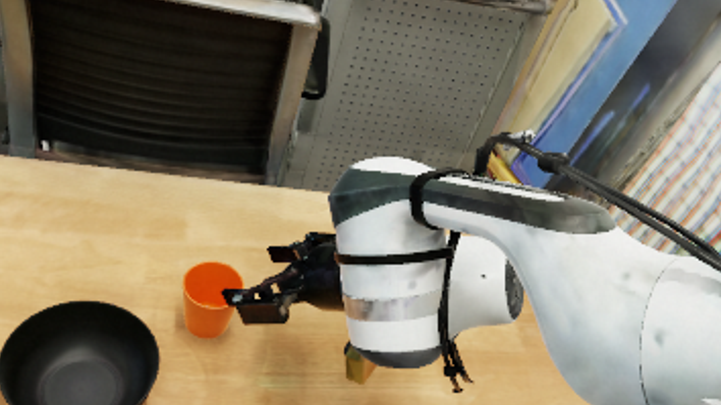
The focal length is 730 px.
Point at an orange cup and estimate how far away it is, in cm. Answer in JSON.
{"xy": [202, 310], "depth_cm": 90.5}
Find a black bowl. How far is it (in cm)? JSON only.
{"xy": [100, 371], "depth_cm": 88.7}
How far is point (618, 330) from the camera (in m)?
0.43
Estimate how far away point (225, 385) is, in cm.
92.5
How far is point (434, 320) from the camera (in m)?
0.62
